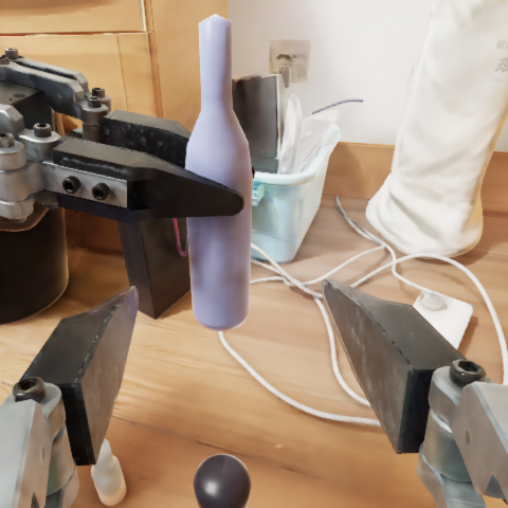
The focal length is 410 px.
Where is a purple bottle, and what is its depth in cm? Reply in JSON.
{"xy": [211, 262], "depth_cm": 14.7}
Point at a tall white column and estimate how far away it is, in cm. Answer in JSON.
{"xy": [455, 102], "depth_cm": 60.4}
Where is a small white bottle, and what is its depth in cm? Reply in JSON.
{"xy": [108, 471], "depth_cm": 38.5}
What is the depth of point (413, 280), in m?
0.688
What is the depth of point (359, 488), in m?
0.411
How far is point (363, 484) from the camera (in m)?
0.415
